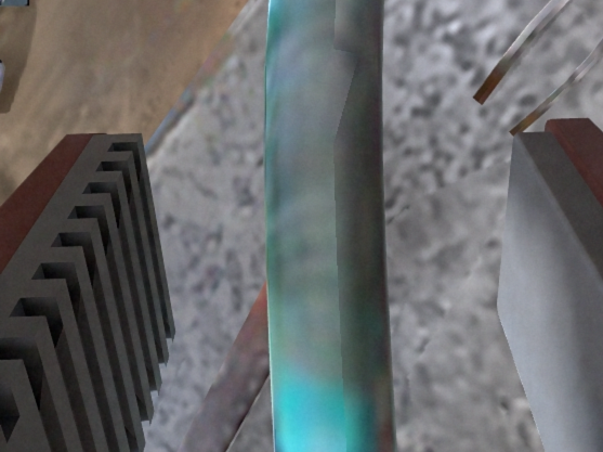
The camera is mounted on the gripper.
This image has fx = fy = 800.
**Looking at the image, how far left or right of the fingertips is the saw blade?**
left 32 mm

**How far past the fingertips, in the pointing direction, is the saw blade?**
78 mm

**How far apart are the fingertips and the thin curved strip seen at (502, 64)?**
101 mm

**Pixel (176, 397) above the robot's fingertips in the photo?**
no

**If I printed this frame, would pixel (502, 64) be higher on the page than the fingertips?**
yes

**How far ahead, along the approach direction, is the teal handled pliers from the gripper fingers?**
7 mm

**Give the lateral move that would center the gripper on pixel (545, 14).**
right 42 mm

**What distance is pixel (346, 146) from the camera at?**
75 mm

